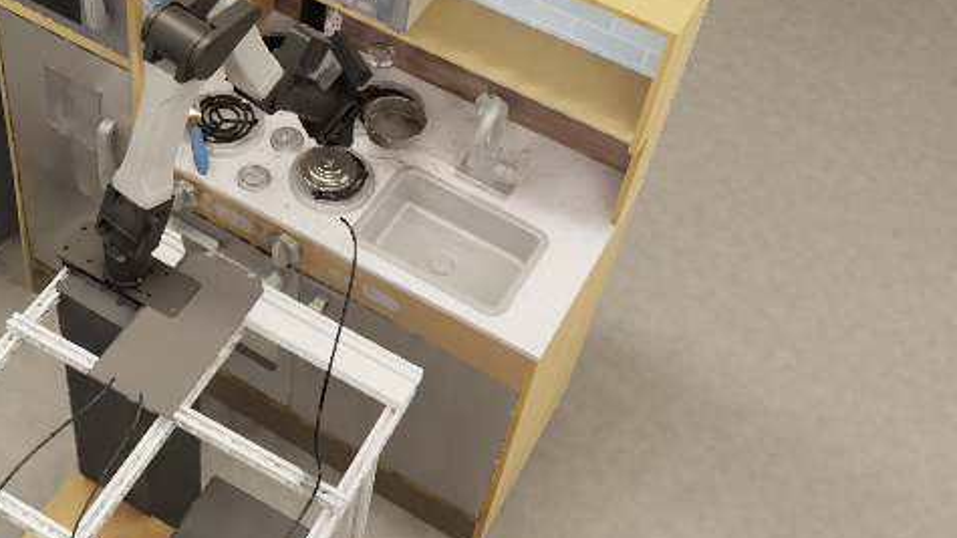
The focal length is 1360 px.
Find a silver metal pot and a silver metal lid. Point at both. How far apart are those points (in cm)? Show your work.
Silver metal pot: at (385, 113), depth ≈ 215.2 cm
Silver metal lid: at (337, 170), depth ≈ 207.2 cm
Gap across the image ≈ 11.5 cm
Depth gap = 215.2 - 207.2 = 8.0 cm
Total distance = √(gap across the image² + depth gap²) = √(11.5² + 8.0²) = 14.0 cm
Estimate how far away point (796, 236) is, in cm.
286.3
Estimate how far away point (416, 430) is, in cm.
220.3
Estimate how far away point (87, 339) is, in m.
1.88
